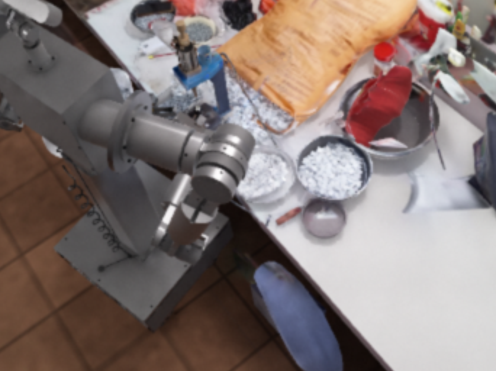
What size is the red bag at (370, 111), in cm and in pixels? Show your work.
True span: about 31.2 cm
Edges: (348, 135), (410, 70)
Span in the image = sqrt((410 - 348)^2 + (135 - 70)^2) = 90 px
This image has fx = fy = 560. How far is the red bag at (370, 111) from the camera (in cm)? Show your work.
Depth = focal length * true span / span in the image = 560 * 31.2 / 90 = 194.1 cm
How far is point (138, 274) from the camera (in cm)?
220.7
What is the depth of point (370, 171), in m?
2.003
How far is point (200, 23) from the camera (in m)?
2.537
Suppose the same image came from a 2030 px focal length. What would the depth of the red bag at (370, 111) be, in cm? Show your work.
Depth = focal length * true span / span in the image = 2030 * 31.2 / 90 = 703.7 cm
